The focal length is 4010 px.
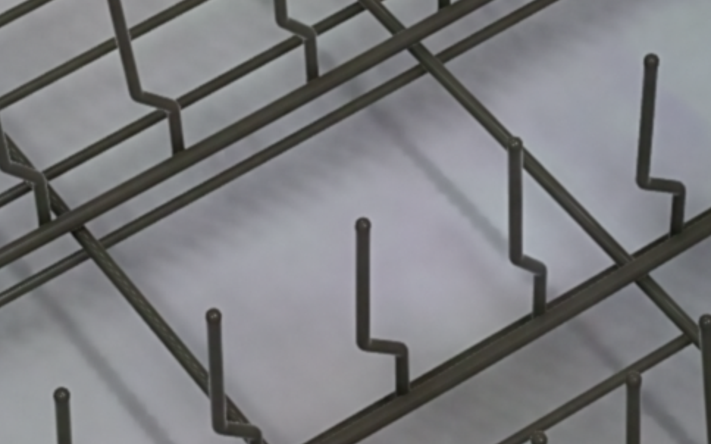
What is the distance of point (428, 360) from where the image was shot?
42.41 inches

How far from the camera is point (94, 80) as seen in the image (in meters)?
1.144

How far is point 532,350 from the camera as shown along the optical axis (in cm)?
107.8

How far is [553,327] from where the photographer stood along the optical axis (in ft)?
3.383

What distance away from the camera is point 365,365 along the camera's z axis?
42.39 inches

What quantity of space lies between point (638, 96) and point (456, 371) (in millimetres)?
145

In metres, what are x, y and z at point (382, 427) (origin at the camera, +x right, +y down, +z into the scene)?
(0.007, 0.052, 1.013)

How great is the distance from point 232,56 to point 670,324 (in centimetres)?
15.6

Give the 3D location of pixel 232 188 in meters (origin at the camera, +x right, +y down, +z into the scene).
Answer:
(-0.034, -0.009, 1.117)

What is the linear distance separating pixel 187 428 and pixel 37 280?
2.24 inches

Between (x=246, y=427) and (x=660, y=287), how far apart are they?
0.410 ft

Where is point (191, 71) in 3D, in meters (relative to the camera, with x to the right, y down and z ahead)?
(-0.047, -0.043, 1.145)

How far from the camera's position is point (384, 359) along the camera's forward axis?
1.078m

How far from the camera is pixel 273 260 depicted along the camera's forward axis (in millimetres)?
1100

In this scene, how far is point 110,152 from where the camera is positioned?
1127 mm

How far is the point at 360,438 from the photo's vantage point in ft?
3.315
